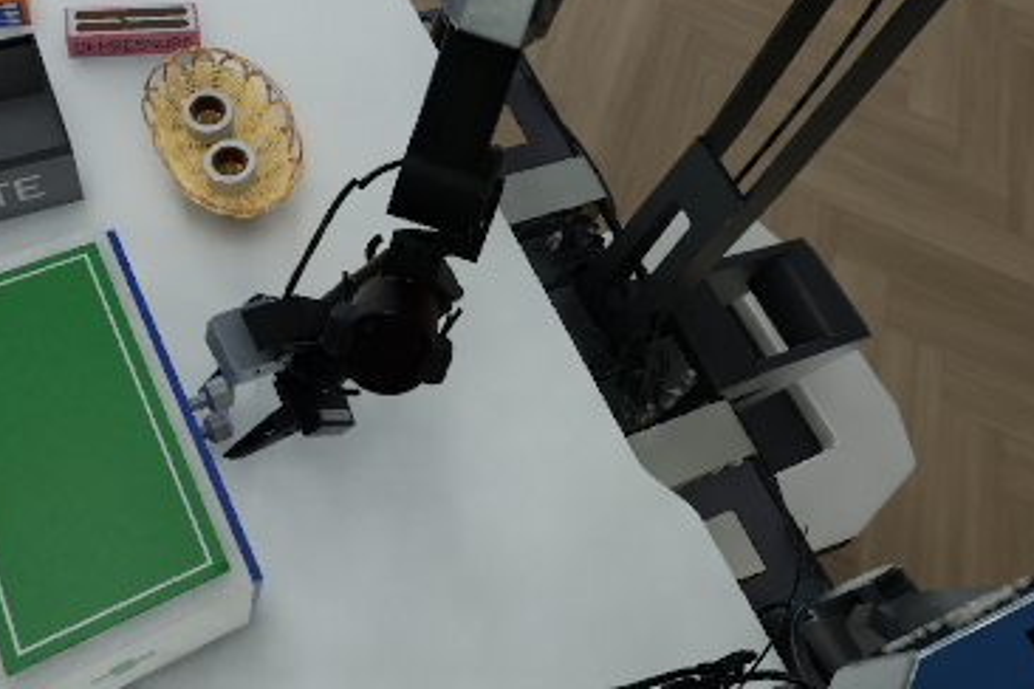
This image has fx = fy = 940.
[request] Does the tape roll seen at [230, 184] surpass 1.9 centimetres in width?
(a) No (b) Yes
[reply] (b)
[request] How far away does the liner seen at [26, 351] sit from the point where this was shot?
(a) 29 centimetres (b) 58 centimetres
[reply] (b)
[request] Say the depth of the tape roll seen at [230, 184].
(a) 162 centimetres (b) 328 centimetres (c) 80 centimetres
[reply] (c)
